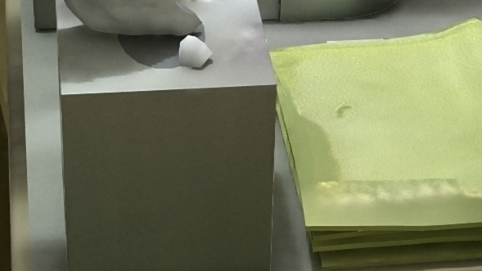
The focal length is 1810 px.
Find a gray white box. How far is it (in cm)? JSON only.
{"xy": [151, 215], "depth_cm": 97.4}
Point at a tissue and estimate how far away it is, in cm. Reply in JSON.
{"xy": [111, 6], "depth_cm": 94.7}
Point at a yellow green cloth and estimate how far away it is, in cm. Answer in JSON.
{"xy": [379, 142], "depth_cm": 106.5}
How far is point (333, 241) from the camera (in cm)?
101.3
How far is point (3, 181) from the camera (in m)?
1.461
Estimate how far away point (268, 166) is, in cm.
96.4
